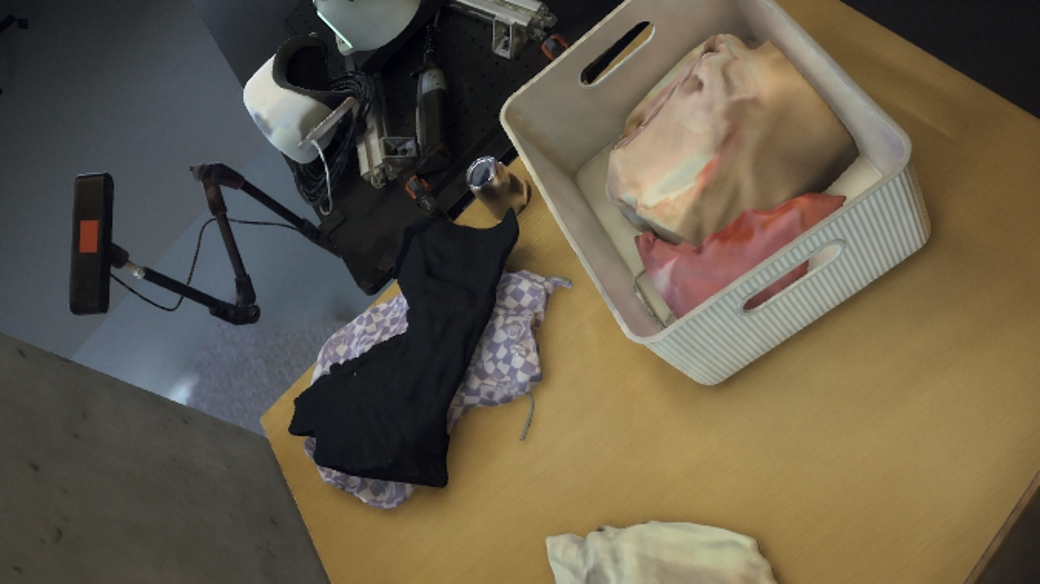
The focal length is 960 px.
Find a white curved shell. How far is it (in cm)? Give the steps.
Location: (295, 88)
Opposite edges: (278, 149), (354, 93)
Apparent size = √((354 − 278)² + (149 − 93)²) = 94 px
Real size ≈ 13.7 cm
Distance = focal length × real size ÷ apparent size = 960 × 13.7 ÷ 94 = 139.9 cm
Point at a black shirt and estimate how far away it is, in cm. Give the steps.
Location: (456, 275)
Opposite edges: (360, 477), (435, 216)
Apparent size = √((435 − 360)² + (477 − 216)²) = 272 px
Real size ≈ 33.7 cm
Distance = focal length × real size ÷ apparent size = 960 × 33.7 ÷ 272 = 118.9 cm
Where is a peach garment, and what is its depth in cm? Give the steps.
Location: (714, 125)
Opposite edges: (634, 228), (805, 78)
Apparent size = √((805 − 634)² + (228 − 78)²) = 227 px
Real size ≈ 23.9 cm
Distance = focal length × real size ÷ apparent size = 960 × 23.9 ÷ 227 = 101.1 cm
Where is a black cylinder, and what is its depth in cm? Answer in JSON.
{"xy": [432, 85], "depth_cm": 137.5}
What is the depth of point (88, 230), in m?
1.13
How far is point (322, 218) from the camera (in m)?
1.49
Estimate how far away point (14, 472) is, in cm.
92.4
